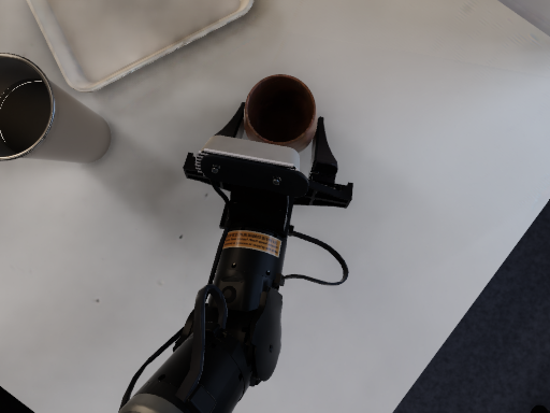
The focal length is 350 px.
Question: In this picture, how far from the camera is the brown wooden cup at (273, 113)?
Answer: 39.1 cm

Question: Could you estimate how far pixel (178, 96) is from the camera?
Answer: 41.0 cm

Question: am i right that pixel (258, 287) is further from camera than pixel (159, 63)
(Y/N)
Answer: N

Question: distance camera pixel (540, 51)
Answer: 40.0 cm

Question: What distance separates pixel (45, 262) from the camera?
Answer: 41.2 cm

